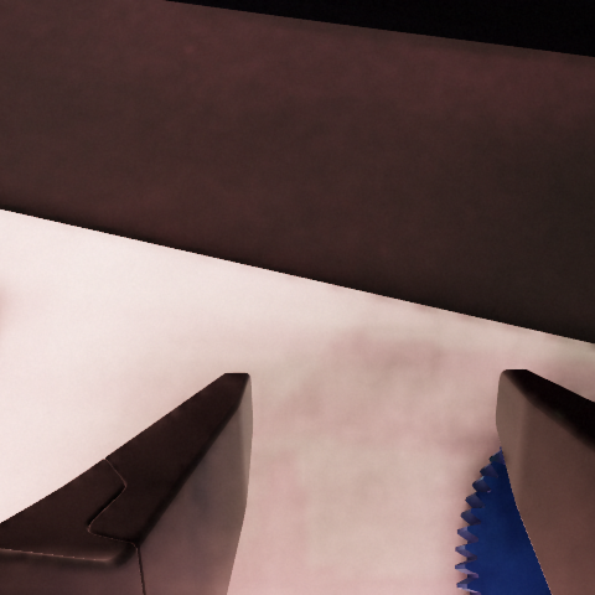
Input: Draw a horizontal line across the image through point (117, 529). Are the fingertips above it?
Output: Yes.
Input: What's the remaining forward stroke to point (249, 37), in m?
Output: About 0.103 m.
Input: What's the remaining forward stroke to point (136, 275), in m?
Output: About 0.047 m.
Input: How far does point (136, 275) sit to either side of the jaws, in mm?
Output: Left by 49 mm.
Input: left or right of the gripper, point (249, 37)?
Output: Left.
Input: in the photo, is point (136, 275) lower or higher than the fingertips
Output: Higher.
